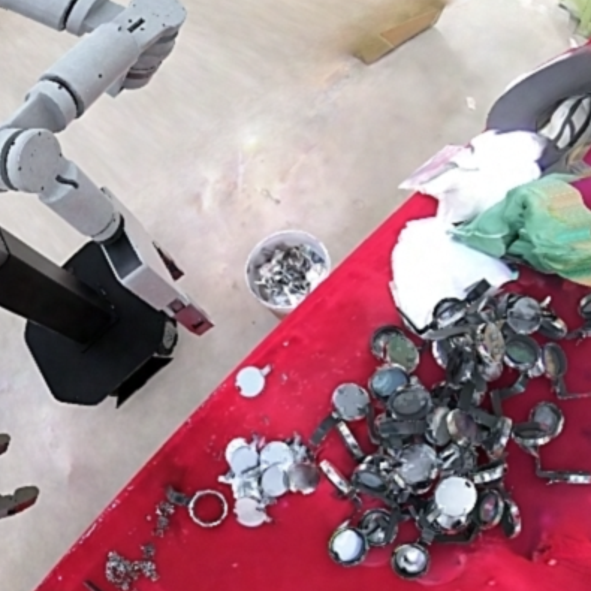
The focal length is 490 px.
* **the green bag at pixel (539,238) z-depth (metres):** 0.678
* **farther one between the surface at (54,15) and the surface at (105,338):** surface at (105,338)
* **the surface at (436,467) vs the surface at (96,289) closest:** surface at (436,467)
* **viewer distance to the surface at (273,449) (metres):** 0.830
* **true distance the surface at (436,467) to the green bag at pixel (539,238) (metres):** 0.382
